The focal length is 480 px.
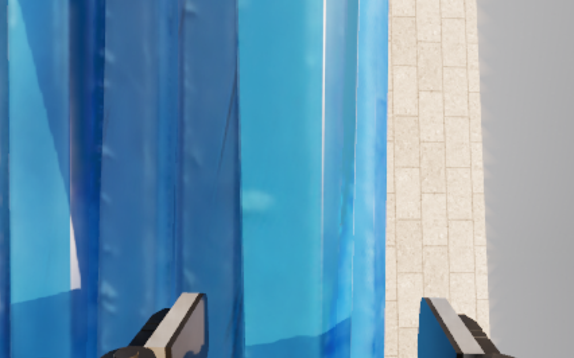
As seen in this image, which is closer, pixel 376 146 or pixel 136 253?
pixel 136 253

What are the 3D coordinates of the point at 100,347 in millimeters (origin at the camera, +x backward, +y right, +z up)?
(-184, -71, -65)

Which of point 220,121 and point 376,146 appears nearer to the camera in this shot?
point 220,121

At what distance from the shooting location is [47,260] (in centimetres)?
18.0

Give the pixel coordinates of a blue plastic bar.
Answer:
(310, 290)

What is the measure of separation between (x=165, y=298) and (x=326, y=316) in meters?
0.079

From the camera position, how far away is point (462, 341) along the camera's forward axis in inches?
4.50

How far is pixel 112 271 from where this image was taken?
18.6 cm

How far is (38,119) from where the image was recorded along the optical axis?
0.597 ft

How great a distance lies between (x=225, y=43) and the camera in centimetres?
18.4

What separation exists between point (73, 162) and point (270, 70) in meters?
0.096

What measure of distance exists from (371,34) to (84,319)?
213mm

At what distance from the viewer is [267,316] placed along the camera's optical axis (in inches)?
5.28

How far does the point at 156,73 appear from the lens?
0.628ft

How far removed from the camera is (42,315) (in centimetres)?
17.9

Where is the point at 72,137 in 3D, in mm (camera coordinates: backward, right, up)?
(-182, -78, 14)

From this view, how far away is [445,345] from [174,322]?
0.070 m
